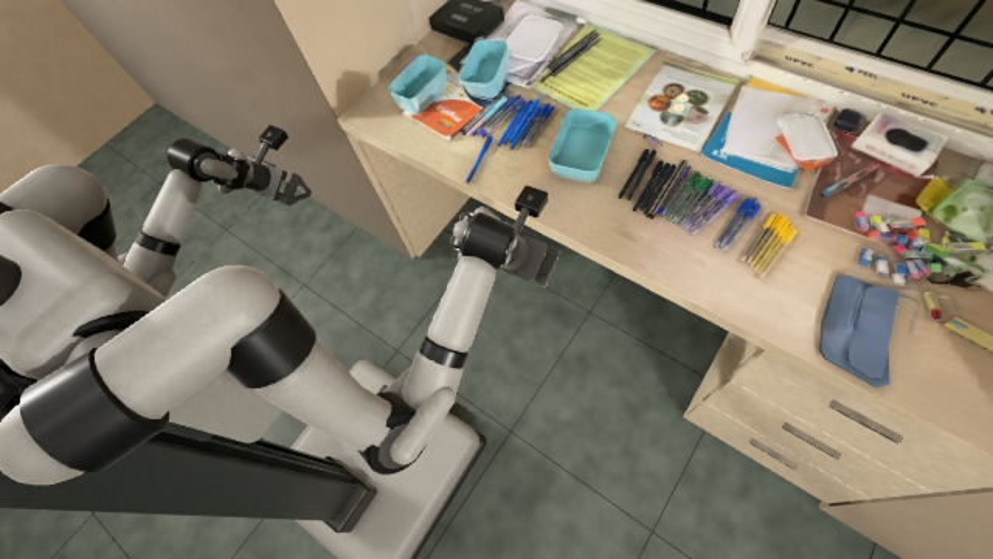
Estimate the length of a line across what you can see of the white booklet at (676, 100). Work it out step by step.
Actual size ≈ 18.8 cm
Edges: (648, 85), (715, 122)
Apparent size = √((715 − 648)² + (122 − 85)²) = 77 px
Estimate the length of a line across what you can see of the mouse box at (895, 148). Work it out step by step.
Actual size ≈ 9.1 cm
Edges: (889, 164), (907, 122)
Apparent size = √((907 − 889)² + (164 − 122)²) = 46 px
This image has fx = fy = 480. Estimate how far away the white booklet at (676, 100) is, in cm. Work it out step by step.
Depth = focal length × actual size / apparent size = 480 × 18.8 / 77 = 117.2 cm
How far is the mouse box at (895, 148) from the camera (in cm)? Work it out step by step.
Depth = focal length × actual size / apparent size = 480 × 9.1 / 46 = 95.0 cm
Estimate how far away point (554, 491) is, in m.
1.48
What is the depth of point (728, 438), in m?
1.40
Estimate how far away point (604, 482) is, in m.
1.48
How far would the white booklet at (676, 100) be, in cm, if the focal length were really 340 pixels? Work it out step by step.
Depth = focal length × actual size / apparent size = 340 × 18.8 / 77 = 83.0 cm
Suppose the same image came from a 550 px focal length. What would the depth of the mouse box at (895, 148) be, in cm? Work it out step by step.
Depth = focal length × actual size / apparent size = 550 × 9.1 / 46 = 108.8 cm
